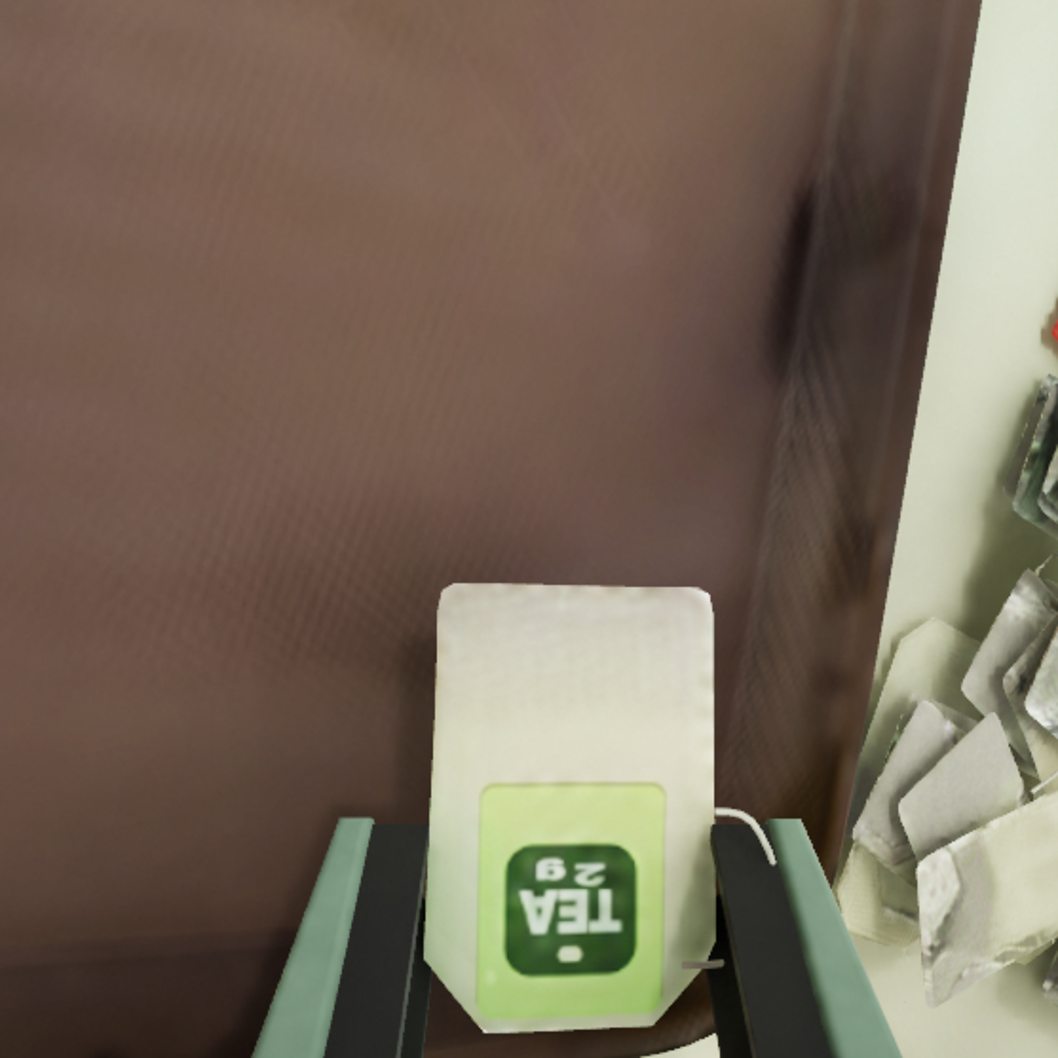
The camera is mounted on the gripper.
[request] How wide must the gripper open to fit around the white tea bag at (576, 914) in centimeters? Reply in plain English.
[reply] Something like 4.1 cm.
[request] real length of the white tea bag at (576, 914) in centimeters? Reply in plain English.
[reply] 6.0 cm end to end.
